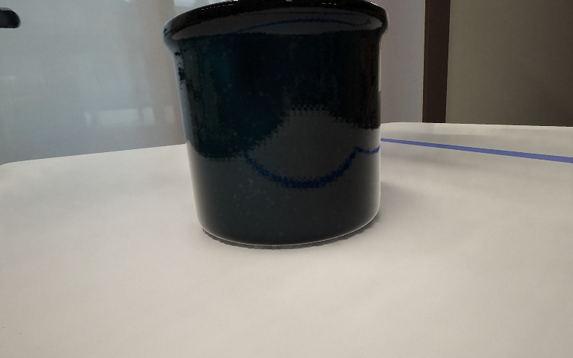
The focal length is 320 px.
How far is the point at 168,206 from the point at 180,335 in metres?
0.13

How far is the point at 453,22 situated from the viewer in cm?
166.0

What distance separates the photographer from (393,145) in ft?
1.30

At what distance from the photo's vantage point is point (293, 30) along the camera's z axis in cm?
11.0

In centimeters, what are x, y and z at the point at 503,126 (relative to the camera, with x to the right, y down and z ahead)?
(35.4, -8.6, 52.7)

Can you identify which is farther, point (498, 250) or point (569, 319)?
point (498, 250)

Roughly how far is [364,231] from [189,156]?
0.280 ft

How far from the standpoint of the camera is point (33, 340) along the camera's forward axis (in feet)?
0.28

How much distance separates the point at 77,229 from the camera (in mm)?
172

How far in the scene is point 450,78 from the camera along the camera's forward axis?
67.73 inches

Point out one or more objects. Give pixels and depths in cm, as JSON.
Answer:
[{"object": "dark mug", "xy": [317, 147], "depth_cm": 12.1}]

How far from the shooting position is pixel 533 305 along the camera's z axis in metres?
0.09

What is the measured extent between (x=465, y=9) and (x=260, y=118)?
200.9 cm

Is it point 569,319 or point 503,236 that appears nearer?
point 569,319

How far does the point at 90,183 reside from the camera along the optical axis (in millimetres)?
291

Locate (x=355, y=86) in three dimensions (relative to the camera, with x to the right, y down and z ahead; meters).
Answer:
(0.026, -0.036, 0.124)

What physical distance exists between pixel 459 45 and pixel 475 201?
6.159ft

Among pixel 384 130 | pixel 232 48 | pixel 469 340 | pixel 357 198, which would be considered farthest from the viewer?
pixel 384 130
